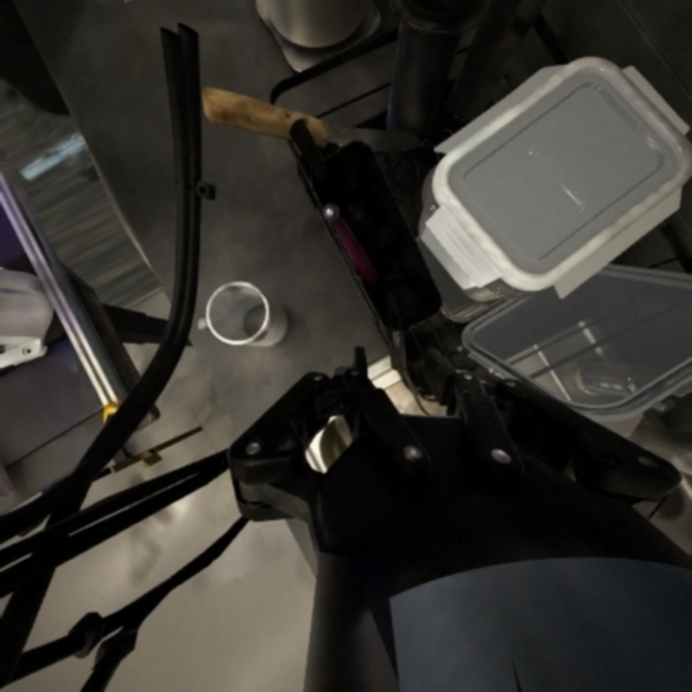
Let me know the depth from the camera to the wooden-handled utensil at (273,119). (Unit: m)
0.225 m
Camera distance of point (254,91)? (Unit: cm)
38.5 cm
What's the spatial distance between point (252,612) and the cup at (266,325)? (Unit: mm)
1642 mm
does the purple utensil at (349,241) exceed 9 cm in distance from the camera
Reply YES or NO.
YES
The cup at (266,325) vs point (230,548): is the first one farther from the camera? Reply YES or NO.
NO
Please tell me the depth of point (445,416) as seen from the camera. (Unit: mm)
96 mm
